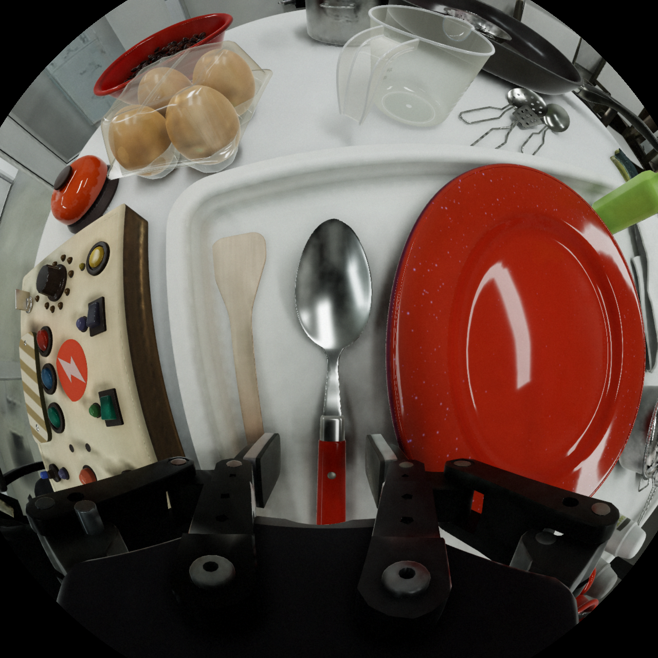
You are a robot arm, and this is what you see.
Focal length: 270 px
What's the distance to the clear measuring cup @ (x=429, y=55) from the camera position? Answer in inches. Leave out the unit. 3.3
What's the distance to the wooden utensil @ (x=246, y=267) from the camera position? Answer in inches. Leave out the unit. 5.5
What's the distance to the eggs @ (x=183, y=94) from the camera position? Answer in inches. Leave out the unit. 3.2
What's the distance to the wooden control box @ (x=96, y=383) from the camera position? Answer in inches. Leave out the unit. 4.4
